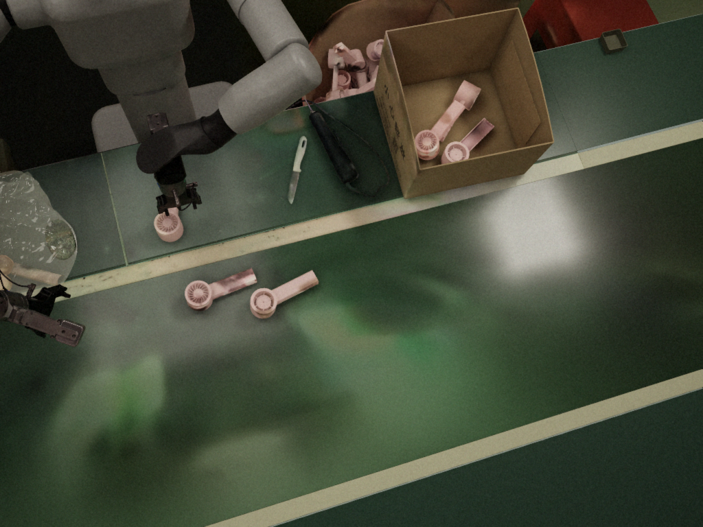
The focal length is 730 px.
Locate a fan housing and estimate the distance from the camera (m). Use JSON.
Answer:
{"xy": [467, 89], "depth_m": 1.838}

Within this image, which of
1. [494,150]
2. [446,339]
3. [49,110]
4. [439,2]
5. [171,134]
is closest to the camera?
[171,134]

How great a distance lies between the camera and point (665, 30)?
201.8cm

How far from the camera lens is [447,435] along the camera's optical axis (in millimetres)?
1667

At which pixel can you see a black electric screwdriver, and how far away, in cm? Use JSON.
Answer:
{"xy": [344, 163], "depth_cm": 178.7}

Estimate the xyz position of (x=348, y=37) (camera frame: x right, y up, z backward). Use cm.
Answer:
(-1.0, 74.8, -242.4)

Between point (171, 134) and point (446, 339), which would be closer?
point (171, 134)

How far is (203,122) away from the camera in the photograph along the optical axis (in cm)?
137.6

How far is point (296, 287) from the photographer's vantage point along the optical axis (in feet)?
5.561

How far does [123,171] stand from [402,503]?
101.7cm

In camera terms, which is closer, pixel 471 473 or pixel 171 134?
pixel 171 134

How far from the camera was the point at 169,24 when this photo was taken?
4.649 ft

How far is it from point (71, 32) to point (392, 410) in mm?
1028

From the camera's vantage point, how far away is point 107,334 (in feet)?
5.474

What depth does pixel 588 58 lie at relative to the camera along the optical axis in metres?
1.973

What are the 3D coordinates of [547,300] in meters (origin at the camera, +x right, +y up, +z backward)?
(0.475, -0.089, -1.776)

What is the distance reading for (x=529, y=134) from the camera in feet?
5.783

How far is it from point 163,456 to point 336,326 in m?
0.480

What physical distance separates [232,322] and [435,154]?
64.5 cm
